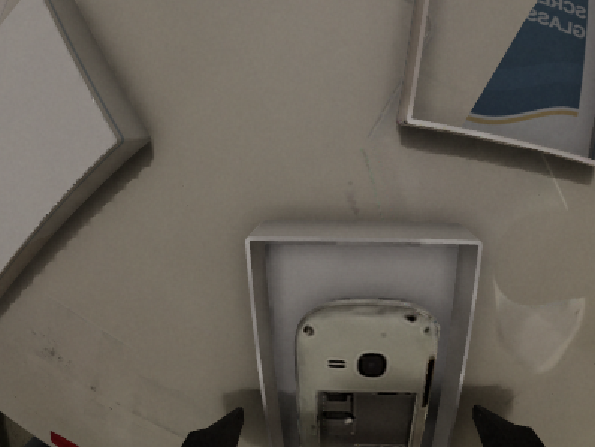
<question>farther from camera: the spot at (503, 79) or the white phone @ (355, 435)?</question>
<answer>the white phone @ (355, 435)</answer>
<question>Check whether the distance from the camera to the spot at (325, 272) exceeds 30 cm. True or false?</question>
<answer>false</answer>
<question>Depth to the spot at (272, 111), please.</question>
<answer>15.2 cm</answer>
